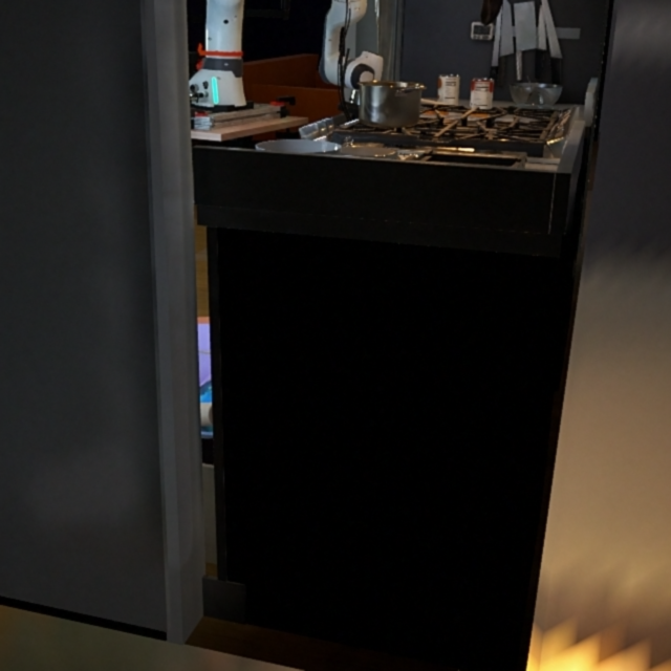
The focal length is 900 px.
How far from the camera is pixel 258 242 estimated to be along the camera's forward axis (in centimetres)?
162.8

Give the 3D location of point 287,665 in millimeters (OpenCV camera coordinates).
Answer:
(-95, 660, 1810)

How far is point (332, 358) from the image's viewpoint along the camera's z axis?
5.451ft

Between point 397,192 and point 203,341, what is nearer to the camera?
point 397,192

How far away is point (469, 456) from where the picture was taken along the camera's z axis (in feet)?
5.41

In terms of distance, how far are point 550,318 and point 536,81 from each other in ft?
7.16

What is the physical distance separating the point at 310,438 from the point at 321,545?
235 millimetres

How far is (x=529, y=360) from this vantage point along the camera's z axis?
1.56 m

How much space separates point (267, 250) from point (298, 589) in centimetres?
71.6

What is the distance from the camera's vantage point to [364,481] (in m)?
1.73

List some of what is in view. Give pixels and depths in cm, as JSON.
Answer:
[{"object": "silver saucepan", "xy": [393, 104], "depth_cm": 229.1}]

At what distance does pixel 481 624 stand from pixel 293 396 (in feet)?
1.90

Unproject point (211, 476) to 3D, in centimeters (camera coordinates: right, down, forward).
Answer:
(-26.1, 29.6, 189.9)

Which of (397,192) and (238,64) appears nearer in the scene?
(397,192)

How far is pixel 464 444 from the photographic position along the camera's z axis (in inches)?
64.68

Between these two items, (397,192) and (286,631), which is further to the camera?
(286,631)

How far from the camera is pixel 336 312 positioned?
1.63 metres

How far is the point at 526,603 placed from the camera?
2.01m
